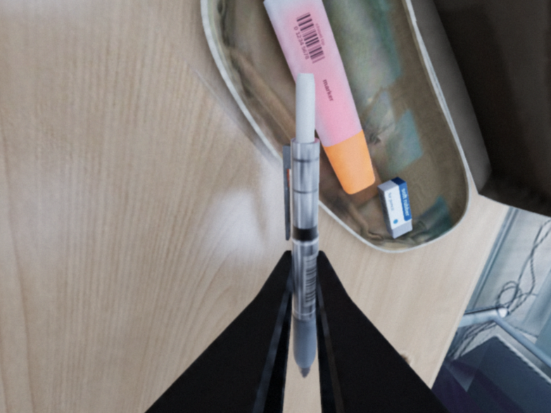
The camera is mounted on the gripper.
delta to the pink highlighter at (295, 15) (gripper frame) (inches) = 0.1 left, 3.7 up, 2.1 forward
